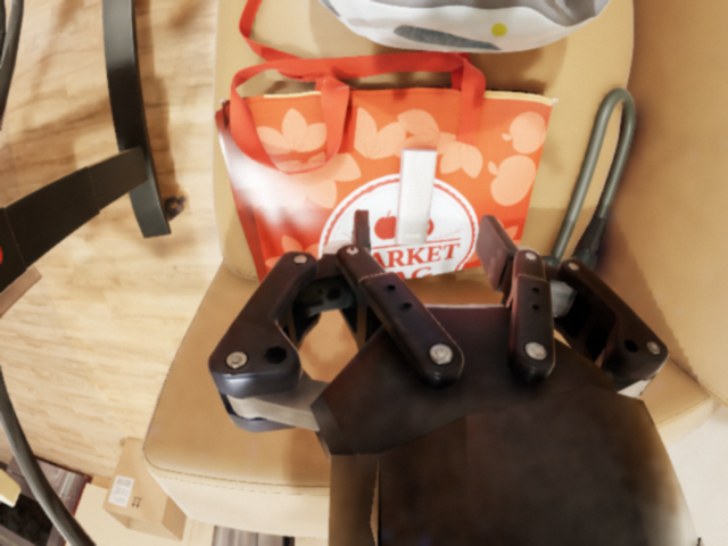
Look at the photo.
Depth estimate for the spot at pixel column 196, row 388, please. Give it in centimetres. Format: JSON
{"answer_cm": 22}
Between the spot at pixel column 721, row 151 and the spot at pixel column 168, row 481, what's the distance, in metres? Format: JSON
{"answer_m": 0.56}
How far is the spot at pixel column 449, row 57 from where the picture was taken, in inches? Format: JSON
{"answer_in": 9}
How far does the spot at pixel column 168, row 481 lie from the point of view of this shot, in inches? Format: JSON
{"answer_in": 7}
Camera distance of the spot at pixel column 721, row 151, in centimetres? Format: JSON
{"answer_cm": 20}
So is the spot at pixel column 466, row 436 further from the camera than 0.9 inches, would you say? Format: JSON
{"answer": true}
